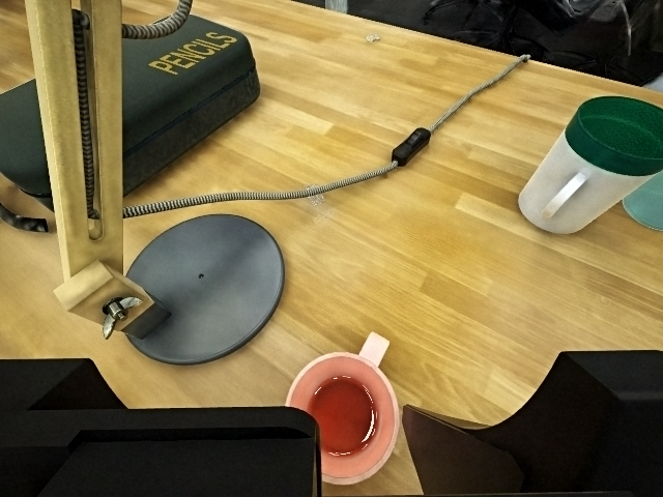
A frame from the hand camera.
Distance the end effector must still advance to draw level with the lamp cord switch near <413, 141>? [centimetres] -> 24.8 cm.
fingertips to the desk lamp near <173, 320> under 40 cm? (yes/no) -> Yes.
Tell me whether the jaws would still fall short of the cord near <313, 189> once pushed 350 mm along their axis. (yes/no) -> No.
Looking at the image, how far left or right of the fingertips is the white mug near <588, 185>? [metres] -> Right 0.209 m.
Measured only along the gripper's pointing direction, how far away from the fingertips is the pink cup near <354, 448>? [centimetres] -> 2.5 cm.
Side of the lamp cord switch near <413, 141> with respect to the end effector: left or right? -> Right.
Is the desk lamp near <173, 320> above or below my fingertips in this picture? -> Above.
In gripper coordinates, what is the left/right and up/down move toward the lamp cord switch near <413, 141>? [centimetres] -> Right 9.9 cm / up 12.9 cm.
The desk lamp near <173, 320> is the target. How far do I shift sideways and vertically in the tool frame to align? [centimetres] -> Left 13.1 cm / down 1.3 cm.
